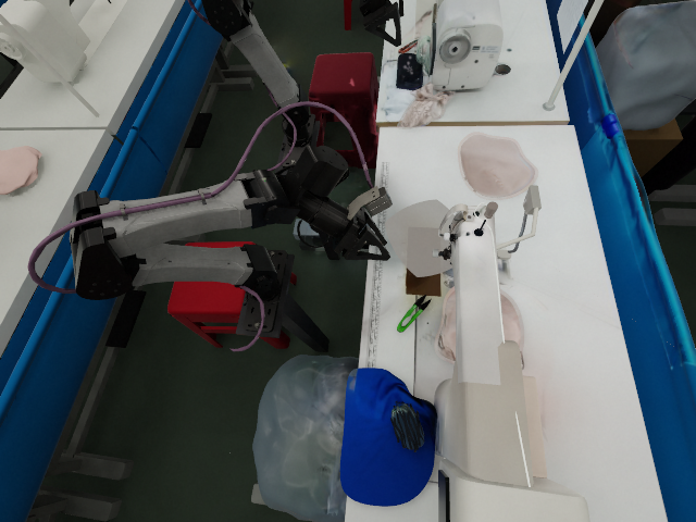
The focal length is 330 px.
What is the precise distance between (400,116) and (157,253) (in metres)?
0.793

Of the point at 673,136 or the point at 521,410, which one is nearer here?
the point at 521,410

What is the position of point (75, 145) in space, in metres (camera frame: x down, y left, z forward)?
(-0.398, 0.936, 1.118)

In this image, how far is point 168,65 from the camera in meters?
1.255

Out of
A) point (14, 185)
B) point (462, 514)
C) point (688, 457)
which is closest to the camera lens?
point (462, 514)

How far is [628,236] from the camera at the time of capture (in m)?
0.830

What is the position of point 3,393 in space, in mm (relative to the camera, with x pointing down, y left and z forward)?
(318, 828, 783)

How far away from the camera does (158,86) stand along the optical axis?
1210 millimetres

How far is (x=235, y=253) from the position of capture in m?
0.613

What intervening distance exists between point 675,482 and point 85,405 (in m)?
1.987

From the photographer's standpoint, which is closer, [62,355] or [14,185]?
[62,355]

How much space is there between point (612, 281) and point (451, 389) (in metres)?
0.626

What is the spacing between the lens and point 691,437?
0.636 metres

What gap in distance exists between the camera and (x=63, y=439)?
1244 millimetres

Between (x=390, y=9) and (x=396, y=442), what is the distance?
2.641 ft

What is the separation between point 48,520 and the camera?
4.161ft

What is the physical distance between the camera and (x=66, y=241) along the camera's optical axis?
1020 mm
